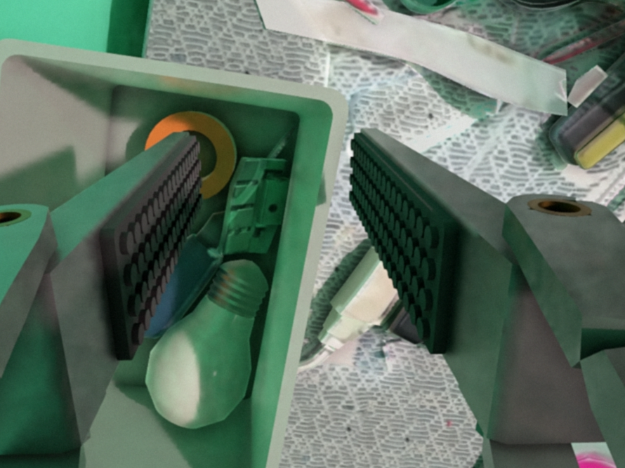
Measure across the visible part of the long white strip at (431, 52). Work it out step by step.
True size ~ 14.6 cm
Edges: (258, 6), (589, 94)
Apparent size = sqrt((589 - 258)**2 + (94 - 6)**2) = 342 px
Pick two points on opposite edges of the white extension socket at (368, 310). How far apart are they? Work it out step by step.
True size ~ 2.7 cm
Edges: (340, 289), (384, 322)
Apparent size = sqrt((384 - 340)**2 + (322 - 289)**2) = 55 px
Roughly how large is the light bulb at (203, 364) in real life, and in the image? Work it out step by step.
True size ~ 7.3 cm
Edges: (162, 415), (268, 286)
Apparent size = sqrt((268 - 162)**2 + (415 - 286)**2) = 167 px
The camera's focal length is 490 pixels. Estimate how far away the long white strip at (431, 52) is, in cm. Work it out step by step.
Distance = focal length * true size / apparent size = 490 * 14.6 / 342 = 20.9 cm
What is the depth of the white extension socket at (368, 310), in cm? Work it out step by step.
Distance = focal length * true size / apparent size = 490 * 2.7 / 55 = 24.1 cm
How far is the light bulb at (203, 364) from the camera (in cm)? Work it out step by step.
Distance = focal length * true size / apparent size = 490 * 7.3 / 167 = 21.4 cm
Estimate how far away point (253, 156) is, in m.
0.234
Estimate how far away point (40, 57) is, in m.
0.142
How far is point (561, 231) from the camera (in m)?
0.045
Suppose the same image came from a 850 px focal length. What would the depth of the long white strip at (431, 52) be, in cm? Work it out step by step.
Distance = focal length * true size / apparent size = 850 * 14.6 / 342 = 36.3 cm
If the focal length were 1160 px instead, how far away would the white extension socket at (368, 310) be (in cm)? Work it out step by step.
Distance = focal length * true size / apparent size = 1160 * 2.7 / 55 = 56.9 cm
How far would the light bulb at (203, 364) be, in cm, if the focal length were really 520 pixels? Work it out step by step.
Distance = focal length * true size / apparent size = 520 * 7.3 / 167 = 22.7 cm
